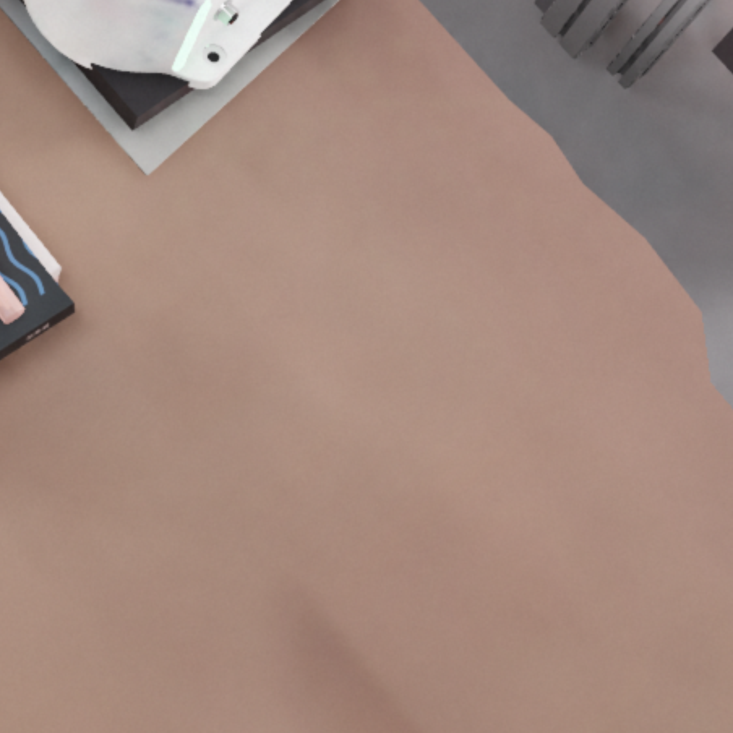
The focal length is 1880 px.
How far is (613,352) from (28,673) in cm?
45.7

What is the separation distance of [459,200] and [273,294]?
0.16 m

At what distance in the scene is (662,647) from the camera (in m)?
1.24

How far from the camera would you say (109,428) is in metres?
1.18

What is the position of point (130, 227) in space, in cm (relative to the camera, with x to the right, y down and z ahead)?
(-15.6, -9.2, 123.1)

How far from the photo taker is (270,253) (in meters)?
1.25

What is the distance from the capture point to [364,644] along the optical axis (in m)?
1.18

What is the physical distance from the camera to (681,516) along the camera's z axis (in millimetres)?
1273

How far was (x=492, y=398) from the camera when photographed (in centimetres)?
126.3

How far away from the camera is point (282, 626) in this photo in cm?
117.0

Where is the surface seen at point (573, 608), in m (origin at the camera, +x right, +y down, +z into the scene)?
(0.133, 0.156, 1.229)

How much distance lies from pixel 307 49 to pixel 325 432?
282mm

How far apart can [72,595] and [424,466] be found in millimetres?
248

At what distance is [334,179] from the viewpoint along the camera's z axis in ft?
4.22

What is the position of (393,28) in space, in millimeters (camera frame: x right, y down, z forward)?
(19, -242, 1340)

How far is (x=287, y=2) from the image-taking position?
50.63 inches
